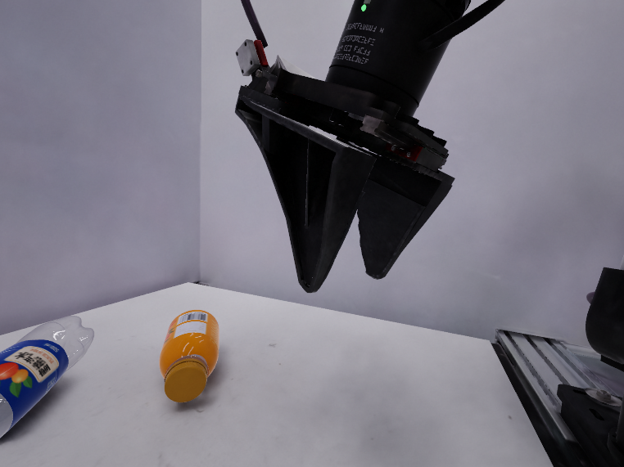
Prompt: Is the orange plastic bottle @ (203, 343) out past 500 millimetres from the camera? True or false?
Response: False

Prompt: Less than 260 millimetres between the lens and the spot at pixel (133, 147)? True or false?
Response: False

Prompt: which is deeper the clear plastic bottle @ (20, 363) or the spot at pixel (567, 95)
Response: spot at pixel (567, 95)

